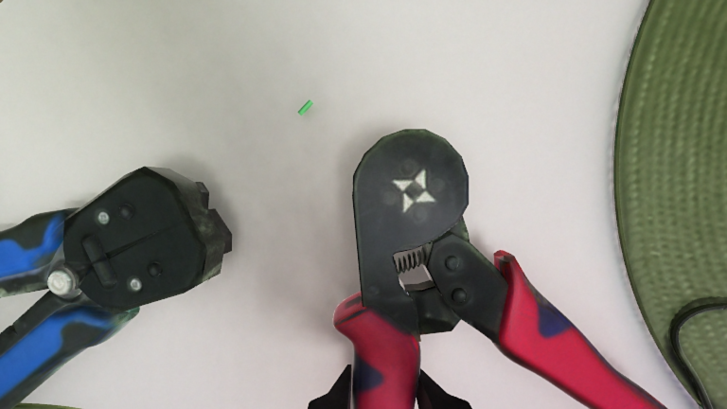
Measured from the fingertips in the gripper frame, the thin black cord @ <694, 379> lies 0.153 metres to the right, 0.009 metres down and 0.011 metres forward.
